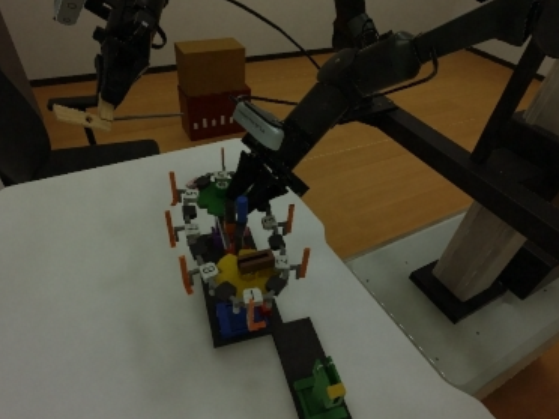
**Depth of the chain at (247,298) from the viewer?
A) 1.303 m
B) 0.241 m
C) 0.742 m
D) 0.423 m**
D

**Tell me how far into the scene the green post at (319,397) sits, measured from the camera.
A) 0.254 m
B) 0.455 m
C) 0.142 m**
B

**Along the viewing direction, how far away is the drive wheel at (229,271)?
A) 0.463 m
B) 0.824 m**
A

**Which has the larger distance to the camera, the carton at (209,77) or the spot at pixel (398,376)?
A) the carton at (209,77)
B) the spot at pixel (398,376)**
A

**How far off is the drive wheel at (229,271) from the chain at (247,298)?
A) 0.079 m
B) 0.055 m**
B

